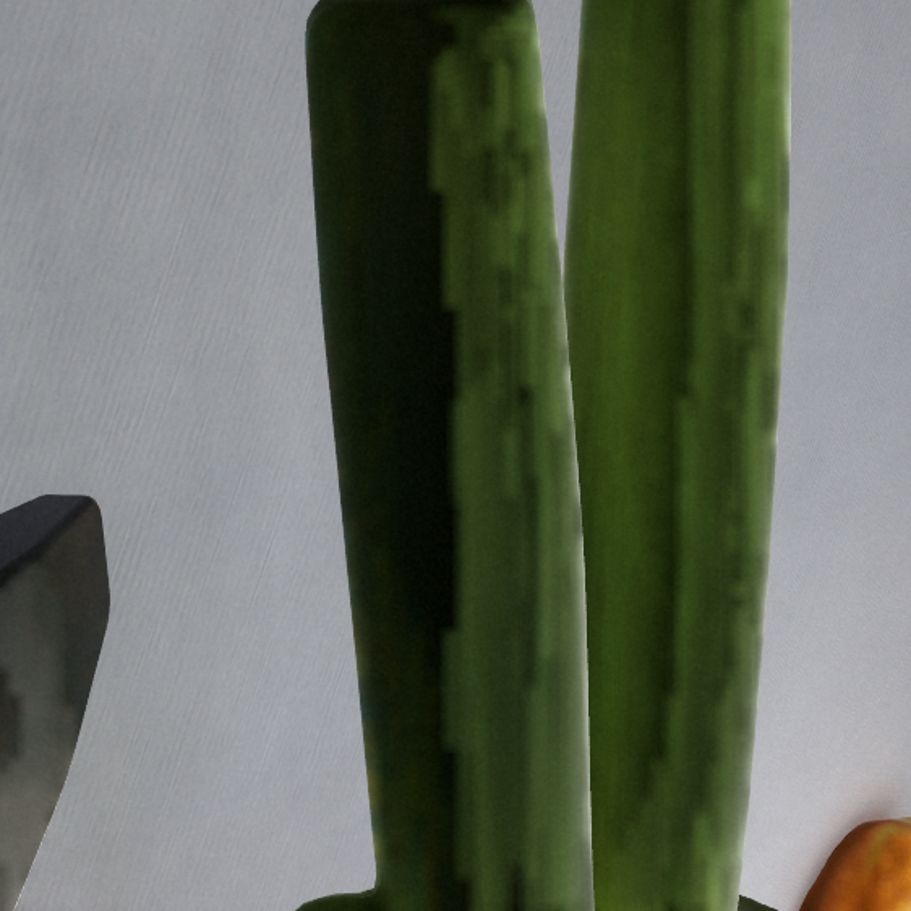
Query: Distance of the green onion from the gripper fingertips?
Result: 14 millimetres.
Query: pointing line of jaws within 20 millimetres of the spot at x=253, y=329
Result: No.
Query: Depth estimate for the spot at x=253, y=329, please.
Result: 203 millimetres.
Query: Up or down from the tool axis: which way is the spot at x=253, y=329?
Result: Down.
